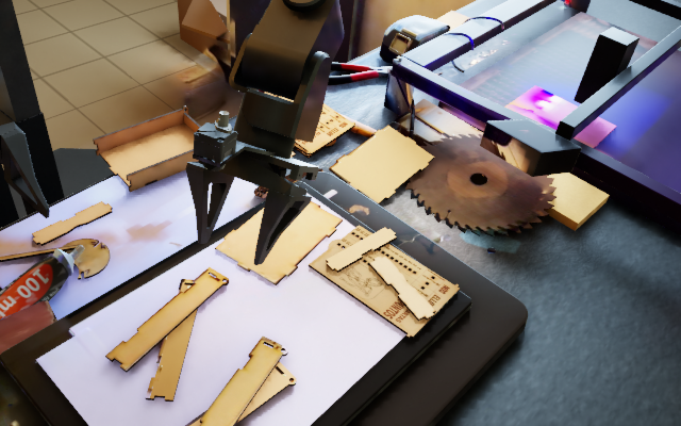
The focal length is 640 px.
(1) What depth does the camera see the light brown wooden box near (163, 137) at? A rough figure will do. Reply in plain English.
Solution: The estimated depth of the light brown wooden box near (163, 137) from the camera is 84 centimetres.
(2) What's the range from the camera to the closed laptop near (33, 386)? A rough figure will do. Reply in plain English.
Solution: The distance from the camera to the closed laptop near (33, 386) comes out to 53 centimetres.
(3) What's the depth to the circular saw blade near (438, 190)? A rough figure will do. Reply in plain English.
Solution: The camera sees the circular saw blade near (438, 190) at a depth of 81 centimetres.
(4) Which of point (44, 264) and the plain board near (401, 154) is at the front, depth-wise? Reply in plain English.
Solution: Looking at point (44, 264) and the plain board near (401, 154), what sits nearer the lens is point (44, 264).
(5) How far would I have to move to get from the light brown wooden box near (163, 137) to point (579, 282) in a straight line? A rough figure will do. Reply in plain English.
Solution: Point (579, 282) lies at a distance from the light brown wooden box near (163, 137) of about 55 centimetres.
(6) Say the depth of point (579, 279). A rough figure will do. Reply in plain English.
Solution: The camera sees point (579, 279) at a depth of 73 centimetres.
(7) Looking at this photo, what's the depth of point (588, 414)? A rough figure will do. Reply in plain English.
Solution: Point (588, 414) appears at a camera distance of 60 centimetres.
